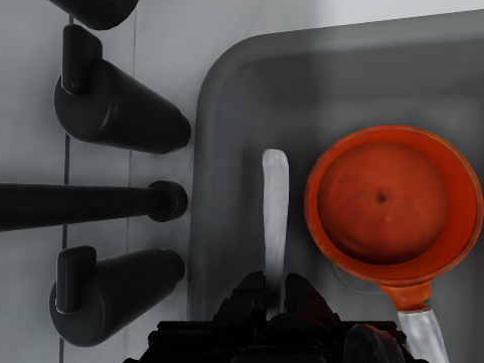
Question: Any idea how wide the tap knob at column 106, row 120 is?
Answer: 0.032 m

